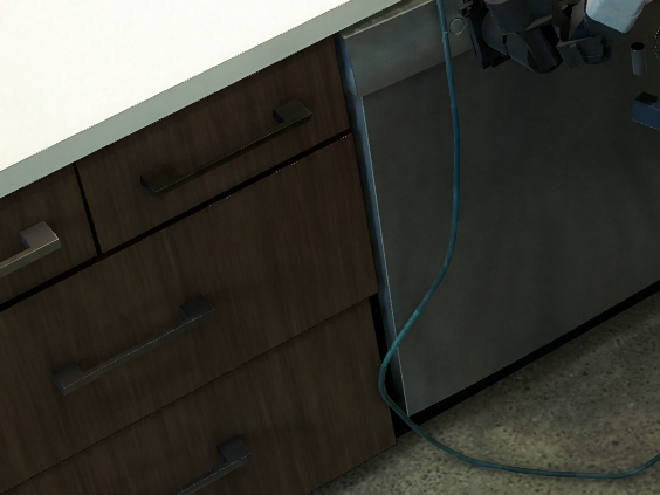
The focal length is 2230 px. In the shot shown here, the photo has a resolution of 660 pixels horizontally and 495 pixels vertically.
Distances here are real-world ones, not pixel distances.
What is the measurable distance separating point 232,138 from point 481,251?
1.643 feet

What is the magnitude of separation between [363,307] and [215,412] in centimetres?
24.9

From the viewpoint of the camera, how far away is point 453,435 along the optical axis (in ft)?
10.971

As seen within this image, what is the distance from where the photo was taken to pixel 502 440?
332.4cm

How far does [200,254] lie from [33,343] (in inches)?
9.50

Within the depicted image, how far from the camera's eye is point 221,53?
2.684 m

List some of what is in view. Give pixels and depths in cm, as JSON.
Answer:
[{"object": "cord", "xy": [428, 297], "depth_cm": 305.4}]

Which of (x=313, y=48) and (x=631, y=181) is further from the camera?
(x=631, y=181)

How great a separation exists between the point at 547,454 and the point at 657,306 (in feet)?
1.117

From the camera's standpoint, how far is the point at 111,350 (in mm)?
2854

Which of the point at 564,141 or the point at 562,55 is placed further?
the point at 564,141

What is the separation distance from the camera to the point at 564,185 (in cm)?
312.2

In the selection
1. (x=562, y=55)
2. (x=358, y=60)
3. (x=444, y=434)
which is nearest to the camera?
(x=562, y=55)

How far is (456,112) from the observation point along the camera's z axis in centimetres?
282.9

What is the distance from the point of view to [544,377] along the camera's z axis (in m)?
3.403

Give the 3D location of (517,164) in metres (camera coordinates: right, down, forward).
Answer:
(0.256, -0.113, 3.041)

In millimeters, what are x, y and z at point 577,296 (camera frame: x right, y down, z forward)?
(364, 72, 3290)

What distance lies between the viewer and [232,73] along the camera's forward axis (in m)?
2.690
